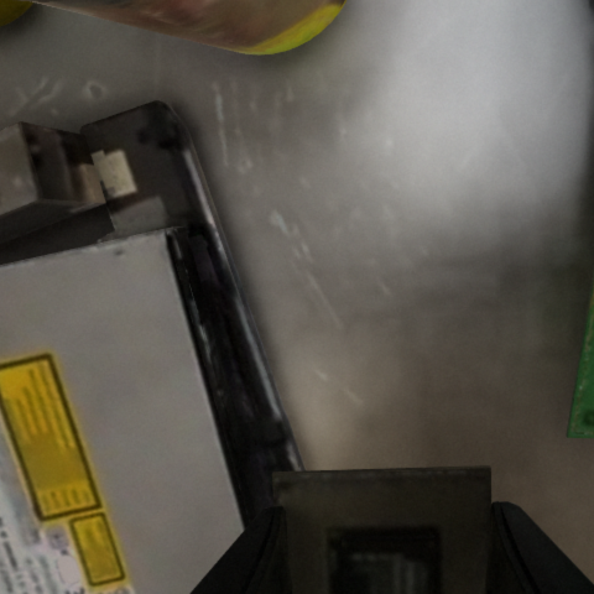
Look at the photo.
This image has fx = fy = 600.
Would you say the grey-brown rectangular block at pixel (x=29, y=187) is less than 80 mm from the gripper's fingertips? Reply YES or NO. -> NO.
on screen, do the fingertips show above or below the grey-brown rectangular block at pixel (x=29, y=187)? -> Below.
